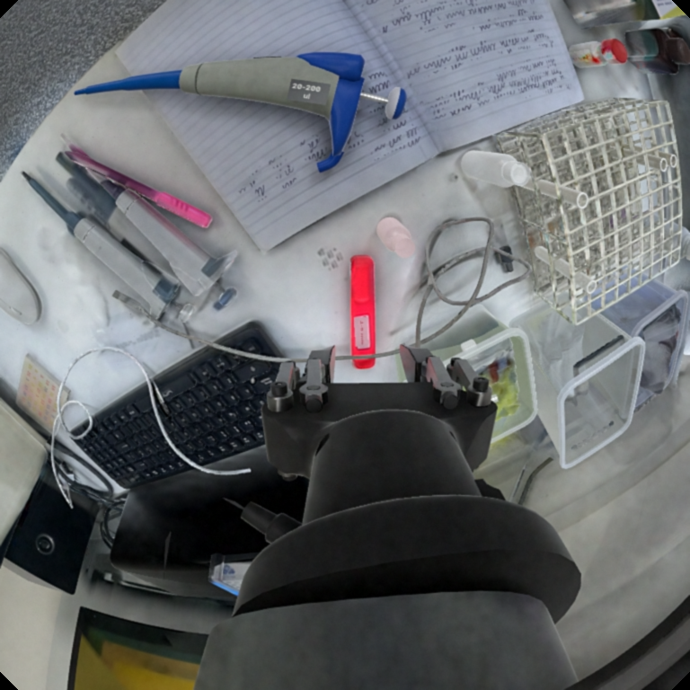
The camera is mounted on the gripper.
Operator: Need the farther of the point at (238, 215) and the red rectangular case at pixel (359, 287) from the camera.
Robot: the red rectangular case at pixel (359, 287)
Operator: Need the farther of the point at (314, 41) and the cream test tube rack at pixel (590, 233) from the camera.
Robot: the cream test tube rack at pixel (590, 233)
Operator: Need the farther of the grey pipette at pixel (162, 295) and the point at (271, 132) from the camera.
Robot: the grey pipette at pixel (162, 295)
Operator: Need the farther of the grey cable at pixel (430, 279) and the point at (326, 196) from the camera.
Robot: the grey cable at pixel (430, 279)
